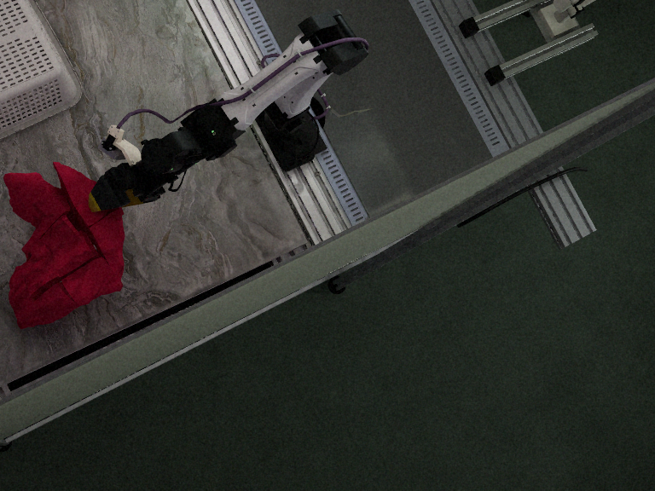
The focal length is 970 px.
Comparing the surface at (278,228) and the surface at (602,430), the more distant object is the surface at (602,430).
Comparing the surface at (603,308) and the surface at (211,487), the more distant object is the surface at (603,308).
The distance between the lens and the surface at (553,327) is 2.9 metres.
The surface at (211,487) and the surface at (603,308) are 1.3 metres apart.
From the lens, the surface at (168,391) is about 2.6 metres away.
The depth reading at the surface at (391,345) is 2.8 metres.
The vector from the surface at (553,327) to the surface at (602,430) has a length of 0.3 metres.
